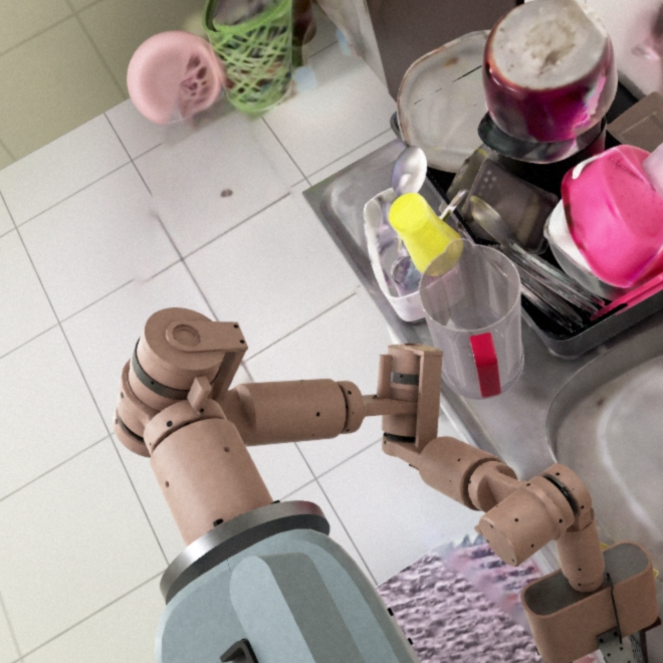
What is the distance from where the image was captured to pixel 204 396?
889 mm

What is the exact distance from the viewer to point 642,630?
106.7 cm

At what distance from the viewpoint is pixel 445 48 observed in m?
1.485

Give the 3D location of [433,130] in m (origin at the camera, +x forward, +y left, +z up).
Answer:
(1.562, -0.173, 0.341)

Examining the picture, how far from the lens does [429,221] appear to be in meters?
1.289

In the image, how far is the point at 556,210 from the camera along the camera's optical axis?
1.318 m

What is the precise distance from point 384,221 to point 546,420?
0.418 m

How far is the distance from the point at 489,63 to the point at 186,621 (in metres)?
0.847

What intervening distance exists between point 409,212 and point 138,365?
0.524 metres

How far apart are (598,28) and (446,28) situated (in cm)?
95.1

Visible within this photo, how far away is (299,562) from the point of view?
23.28 inches

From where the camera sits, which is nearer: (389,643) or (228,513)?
(389,643)

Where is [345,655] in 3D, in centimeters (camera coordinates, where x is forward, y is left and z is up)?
(55.6, -0.8, -19.7)

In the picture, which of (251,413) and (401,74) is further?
(401,74)

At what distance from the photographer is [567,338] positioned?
1.285m

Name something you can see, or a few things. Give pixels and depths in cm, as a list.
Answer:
- clear jug (489,283): 132.5 cm
- pink bowl (632,247): 120.4 cm

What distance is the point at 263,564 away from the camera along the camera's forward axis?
0.573 meters

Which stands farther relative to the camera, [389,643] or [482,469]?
[482,469]
